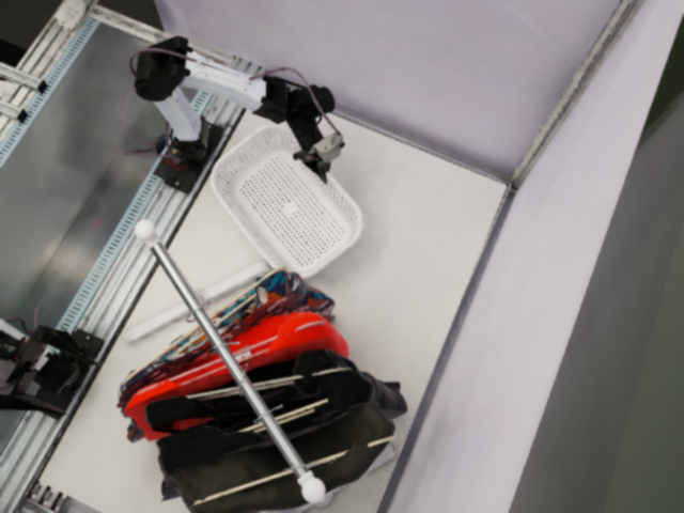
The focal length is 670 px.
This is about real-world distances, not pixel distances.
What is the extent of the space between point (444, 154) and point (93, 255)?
0.930 metres

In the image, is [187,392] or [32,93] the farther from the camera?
[32,93]

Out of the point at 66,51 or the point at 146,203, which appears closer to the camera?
the point at 146,203

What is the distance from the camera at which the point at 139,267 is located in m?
1.625

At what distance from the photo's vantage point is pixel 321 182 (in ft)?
5.324

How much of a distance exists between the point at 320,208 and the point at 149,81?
1.685 ft

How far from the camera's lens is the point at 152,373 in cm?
111.6

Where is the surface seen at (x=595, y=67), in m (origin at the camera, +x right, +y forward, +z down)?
(0.467, 1.227, -0.347)

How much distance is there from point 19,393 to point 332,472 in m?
0.536

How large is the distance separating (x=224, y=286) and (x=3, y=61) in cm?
172.5

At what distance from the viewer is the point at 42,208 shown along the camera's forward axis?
1664 millimetres

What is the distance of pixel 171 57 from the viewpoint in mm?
1301

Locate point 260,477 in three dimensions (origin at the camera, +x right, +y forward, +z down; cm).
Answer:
(-13.1, 107.3, 35.5)

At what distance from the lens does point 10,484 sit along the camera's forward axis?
4.801ft

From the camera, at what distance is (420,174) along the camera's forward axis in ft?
5.656

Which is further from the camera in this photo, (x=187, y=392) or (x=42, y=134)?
(x=42, y=134)

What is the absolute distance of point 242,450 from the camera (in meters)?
1.072
